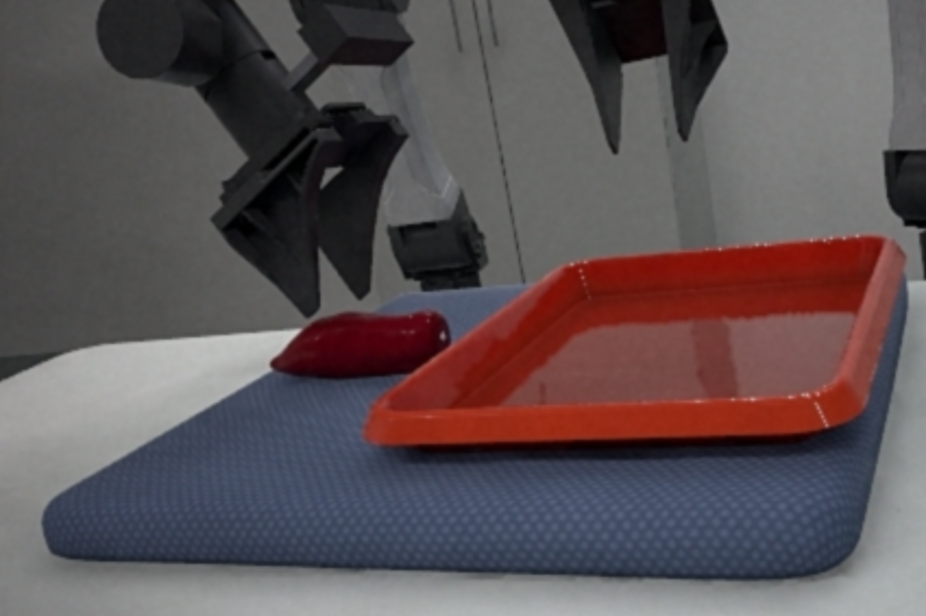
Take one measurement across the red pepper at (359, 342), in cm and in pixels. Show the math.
Actual size ≈ 4.5 cm
Edge pixels: (359, 311), (361, 378)
Apparent size = √((361 - 359)² + (378 - 311)²) = 67 px
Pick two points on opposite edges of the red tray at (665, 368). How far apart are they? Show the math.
Actual size ≈ 26.4 cm
Edge pixels: (409, 376), (886, 334)
Apparent size = √((886 - 409)² + (376 - 334)²) = 479 px
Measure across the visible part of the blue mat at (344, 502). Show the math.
Actual size ≈ 45.1 cm
Edge pixels: (48, 549), (886, 419)
Apparent size = √((886 - 48)² + (549 - 419)²) = 848 px
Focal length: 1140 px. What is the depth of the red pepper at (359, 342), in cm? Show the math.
Distance = focal length × actual size / apparent size = 1140 × 4.5 / 67 = 76.6 cm
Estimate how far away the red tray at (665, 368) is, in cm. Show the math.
Distance = focal length × actual size / apparent size = 1140 × 26.4 / 479 = 62.8 cm
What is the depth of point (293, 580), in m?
0.56
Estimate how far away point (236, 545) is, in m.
0.58
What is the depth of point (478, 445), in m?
0.58
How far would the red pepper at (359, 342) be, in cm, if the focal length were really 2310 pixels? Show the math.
Distance = focal length × actual size / apparent size = 2310 × 4.5 / 67 = 155.1 cm
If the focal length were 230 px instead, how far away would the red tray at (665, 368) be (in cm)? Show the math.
Distance = focal length × actual size / apparent size = 230 × 26.4 / 479 = 12.7 cm
